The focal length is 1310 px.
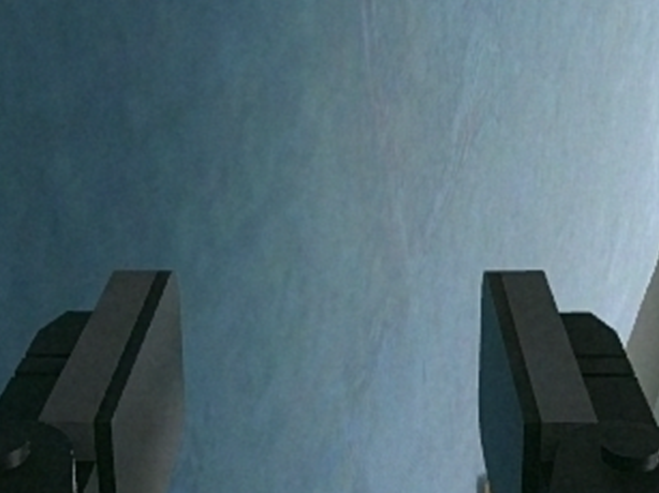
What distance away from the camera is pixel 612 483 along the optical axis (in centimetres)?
10.7

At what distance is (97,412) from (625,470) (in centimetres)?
4.7

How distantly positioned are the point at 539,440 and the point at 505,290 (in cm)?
2.8

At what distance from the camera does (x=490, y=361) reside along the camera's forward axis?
0.145 m

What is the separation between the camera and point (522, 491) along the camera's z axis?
120mm

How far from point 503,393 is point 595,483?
2.7 centimetres

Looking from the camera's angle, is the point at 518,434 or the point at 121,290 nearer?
the point at 518,434

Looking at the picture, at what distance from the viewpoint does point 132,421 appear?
12.8cm

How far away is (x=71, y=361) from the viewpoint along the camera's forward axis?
0.130 meters

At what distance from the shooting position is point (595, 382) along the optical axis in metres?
0.132

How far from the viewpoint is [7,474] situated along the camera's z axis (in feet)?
0.359

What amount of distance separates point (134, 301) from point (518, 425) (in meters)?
0.045

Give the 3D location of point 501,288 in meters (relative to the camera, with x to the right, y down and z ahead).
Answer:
(0.019, 0.005, 0.144)

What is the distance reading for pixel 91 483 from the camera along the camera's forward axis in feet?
0.389

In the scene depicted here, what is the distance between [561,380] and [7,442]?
5.0 cm

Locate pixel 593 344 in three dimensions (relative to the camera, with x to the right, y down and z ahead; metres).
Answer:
(0.028, 0.010, 0.140)

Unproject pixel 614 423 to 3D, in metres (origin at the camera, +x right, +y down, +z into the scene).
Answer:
(0.025, 0.015, 0.115)

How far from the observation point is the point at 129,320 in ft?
0.452
